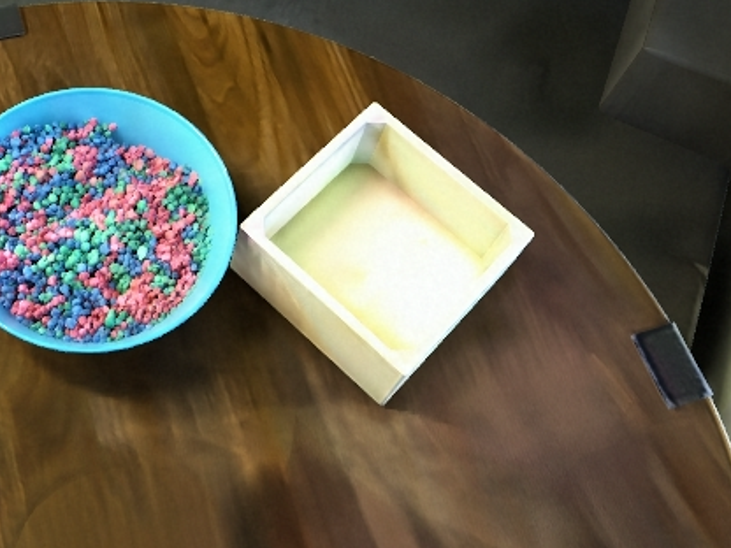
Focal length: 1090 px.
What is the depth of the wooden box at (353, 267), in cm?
69.1
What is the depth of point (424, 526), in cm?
64.4
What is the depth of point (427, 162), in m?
0.696
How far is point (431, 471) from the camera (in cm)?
65.9
